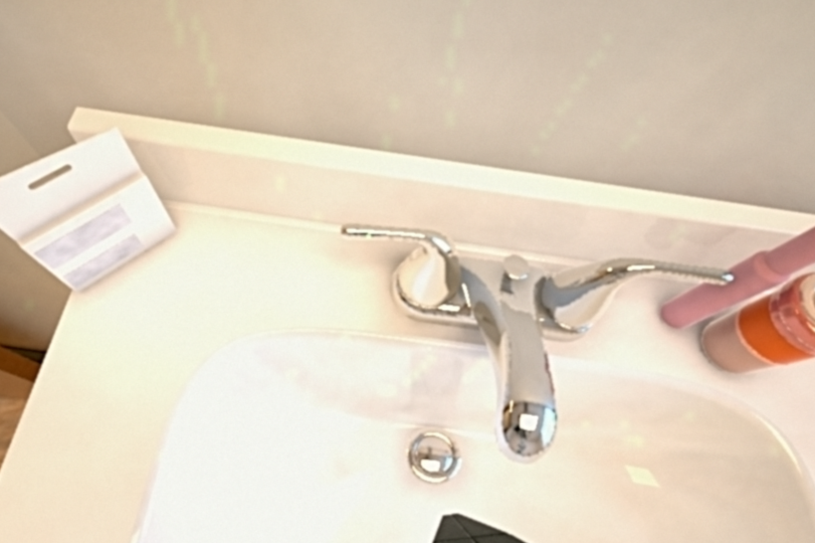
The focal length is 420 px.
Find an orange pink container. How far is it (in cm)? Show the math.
Location: (753, 332)
Edge pixels: (741, 307), (769, 368)
Span in the image = √((769 - 741)² + (368 - 307)²) = 67 px
Actual span ≈ 4.3 cm
Distance from the camera = focal length × actual span / span in the image = 420 × 4.3 / 67 = 27.0 cm
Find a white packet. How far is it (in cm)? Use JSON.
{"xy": [112, 221], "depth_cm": 26.7}
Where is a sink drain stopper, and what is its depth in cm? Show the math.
Location: (439, 449)
Edge pixels: (433, 435), (433, 474)
Span in the image = 474 - 435 = 39 px
Actual span ≈ 3.6 cm
Distance from the camera = focal length × actual span / span in the image = 420 × 3.6 / 39 = 38.8 cm
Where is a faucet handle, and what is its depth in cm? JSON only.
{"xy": [587, 300], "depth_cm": 26.7}
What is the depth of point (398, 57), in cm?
22.8
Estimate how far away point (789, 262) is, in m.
0.230
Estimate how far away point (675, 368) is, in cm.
30.0
